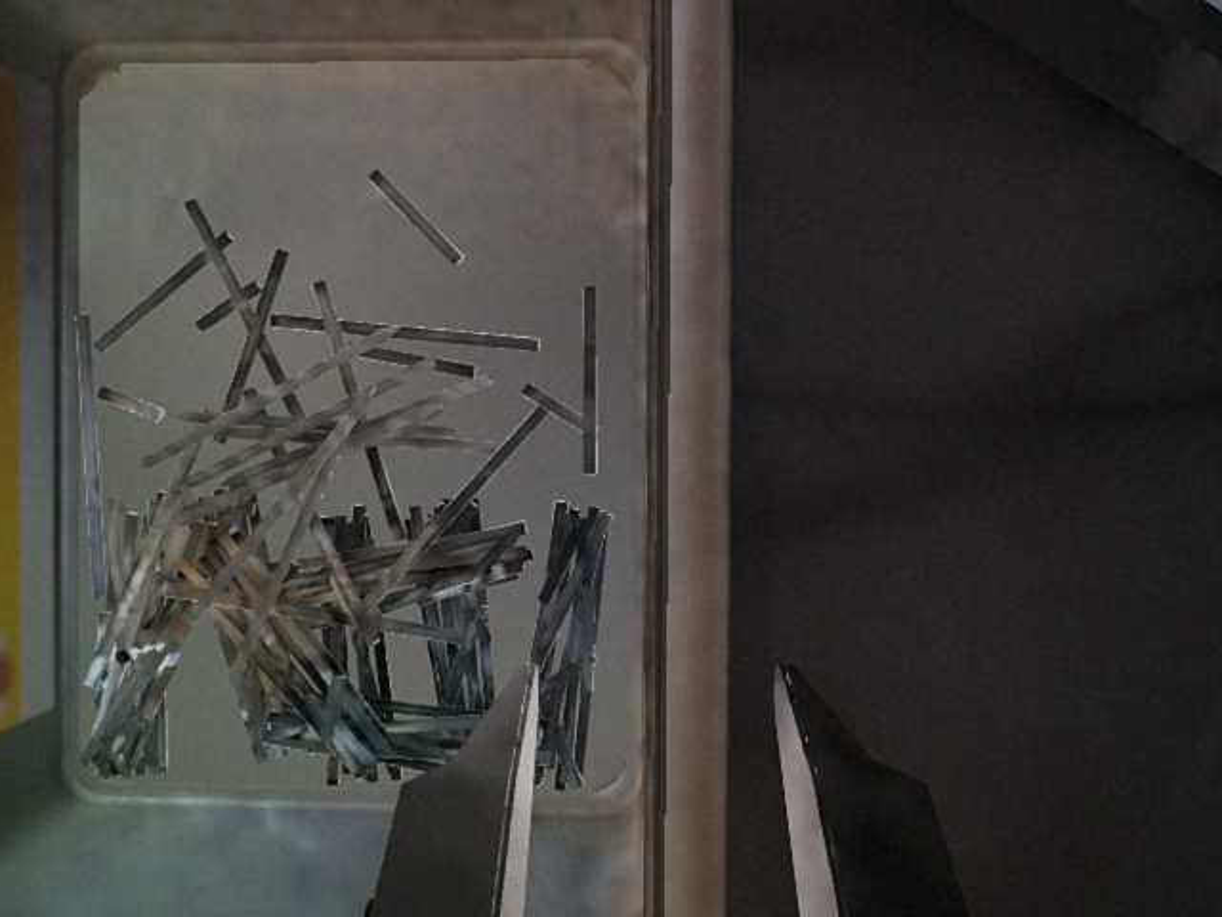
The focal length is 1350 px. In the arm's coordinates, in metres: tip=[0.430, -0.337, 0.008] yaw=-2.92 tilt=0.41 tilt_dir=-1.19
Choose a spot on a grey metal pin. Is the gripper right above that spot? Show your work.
Grey metal pin: pixel (304, 425)
Where the gripper would land: (659, 669)
Gap right in the image ≈ -0.079 m
Gap up in the image ≈ 0.034 m
Image right, in the arm's axes = (cos(yaw), sin(yaw)) = (cos(-2.92), sin(-2.92)) = (-0.976, -0.220)
Image up, in the arm's axes = (-sin(yaw), cos(yaw)) = (0.220, -0.976)
Move = gap right * image right + gap up * image up = -0.079 * (-0.976, -0.220) + 0.034 * (0.220, -0.976) = (0.085, -0.016) m
Target = tip + move = (0.430, -0.337) + (0.085, -0.016) = (0.515, -0.353) m
Distance to move = sqrt(0.085^2 + (-0.016)^2) = 0.086 m
Lined up (within 0.02 m)? 0.086 >= 0.02, so no
